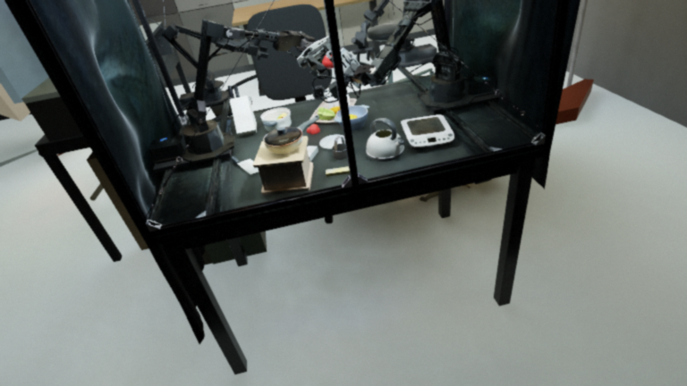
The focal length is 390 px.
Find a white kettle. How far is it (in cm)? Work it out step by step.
Location: (393, 146)
Endpoints: (385, 117), (385, 161)
Span in the image = 161 − 117 = 44 px
Actual span ≈ 13.9 cm
Depth = focal length × actual span / span in the image = 390 × 13.9 / 44 = 123.2 cm
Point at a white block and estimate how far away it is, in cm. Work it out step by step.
Location: (242, 125)
Endpoints: (240, 97), (247, 133)
Span in the image = √((247 − 240)² + (133 − 97)²) = 37 px
Actual span ≈ 14.3 cm
Depth = focal length × actual span / span in the image = 390 × 14.3 / 37 = 150.7 cm
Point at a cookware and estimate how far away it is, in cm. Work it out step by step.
Location: (270, 139)
Endpoints: (264, 136), (302, 136)
Span in the image = 302 − 264 = 38 px
Actual span ≈ 11.6 cm
Depth = focal length × actual span / span in the image = 390 × 11.6 / 38 = 119.1 cm
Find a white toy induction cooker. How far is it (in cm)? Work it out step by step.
Location: (436, 126)
Endpoints: (406, 135), (451, 128)
Span in the image = √((451 − 406)² + (135 − 128)²) = 46 px
Actual span ≈ 15.4 cm
Depth = focal length × actual span / span in the image = 390 × 15.4 / 46 = 130.6 cm
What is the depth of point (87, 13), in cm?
108.4
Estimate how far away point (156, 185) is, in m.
1.472
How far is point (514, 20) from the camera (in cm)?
138.7
